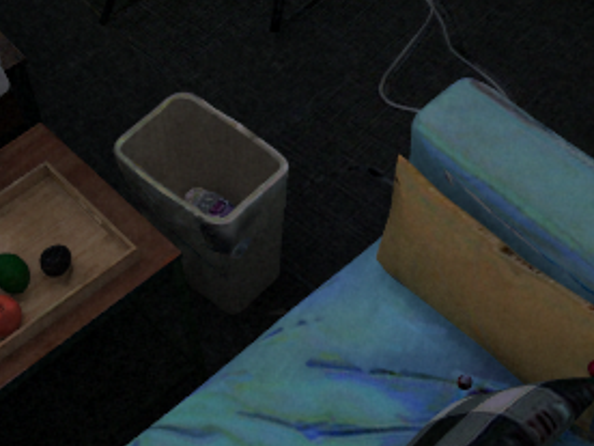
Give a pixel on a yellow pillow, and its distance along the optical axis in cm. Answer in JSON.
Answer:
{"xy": [437, 270], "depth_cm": 247.4}

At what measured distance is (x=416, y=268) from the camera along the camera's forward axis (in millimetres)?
2516

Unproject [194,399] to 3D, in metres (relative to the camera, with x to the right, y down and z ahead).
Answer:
(-0.177, 0.305, 2.535)

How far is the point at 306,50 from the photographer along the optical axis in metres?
3.642

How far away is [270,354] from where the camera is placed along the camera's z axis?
101.14 inches

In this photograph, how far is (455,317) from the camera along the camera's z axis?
2492 millimetres

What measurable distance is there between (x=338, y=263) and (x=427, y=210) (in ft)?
2.606

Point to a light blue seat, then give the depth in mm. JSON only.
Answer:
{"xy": [332, 371], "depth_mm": 2538}

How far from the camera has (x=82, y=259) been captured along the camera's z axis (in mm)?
2702

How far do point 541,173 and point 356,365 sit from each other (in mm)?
460

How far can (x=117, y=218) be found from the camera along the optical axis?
2758 millimetres

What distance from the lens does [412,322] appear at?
2589mm

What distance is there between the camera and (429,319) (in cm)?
258.9

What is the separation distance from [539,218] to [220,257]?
31.01 inches

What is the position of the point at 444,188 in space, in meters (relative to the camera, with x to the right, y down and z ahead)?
(0.263, -0.061, 2.597)

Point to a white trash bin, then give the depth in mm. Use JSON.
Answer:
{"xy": [149, 154], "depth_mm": 3072}

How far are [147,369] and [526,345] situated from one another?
0.928m
